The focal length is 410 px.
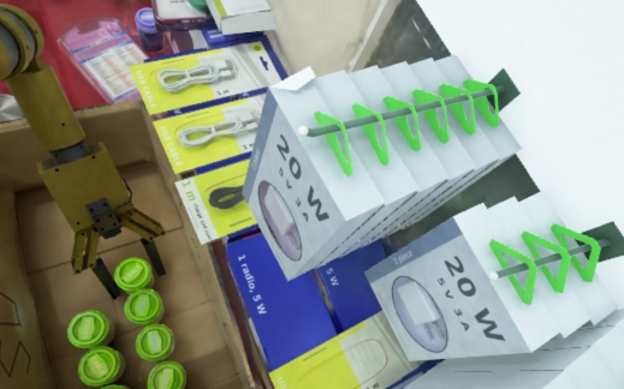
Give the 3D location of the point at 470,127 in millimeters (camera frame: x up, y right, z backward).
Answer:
(49, 116, -300)

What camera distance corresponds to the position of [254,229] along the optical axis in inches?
22.12

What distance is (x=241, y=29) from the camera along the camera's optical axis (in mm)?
623

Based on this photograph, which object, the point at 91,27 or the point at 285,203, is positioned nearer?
the point at 285,203

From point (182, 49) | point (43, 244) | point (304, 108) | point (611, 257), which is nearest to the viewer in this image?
point (304, 108)

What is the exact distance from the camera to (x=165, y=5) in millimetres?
640

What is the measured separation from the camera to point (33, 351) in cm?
58.3

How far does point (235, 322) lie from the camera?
522 millimetres

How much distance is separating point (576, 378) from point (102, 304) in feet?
2.127

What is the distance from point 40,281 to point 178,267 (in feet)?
0.666

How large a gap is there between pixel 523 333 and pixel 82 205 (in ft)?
1.774

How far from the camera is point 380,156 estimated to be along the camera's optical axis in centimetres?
25.7

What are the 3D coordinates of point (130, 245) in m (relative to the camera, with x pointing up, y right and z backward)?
(-0.087, -0.305, -0.706)

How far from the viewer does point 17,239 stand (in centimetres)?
65.7

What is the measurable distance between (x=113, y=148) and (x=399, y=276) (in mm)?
534

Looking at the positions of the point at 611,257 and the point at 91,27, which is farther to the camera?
the point at 91,27

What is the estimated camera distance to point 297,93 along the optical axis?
0.259 metres

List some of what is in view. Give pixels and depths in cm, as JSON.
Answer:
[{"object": "charger box", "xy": [578, 270], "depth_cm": 28.5}]
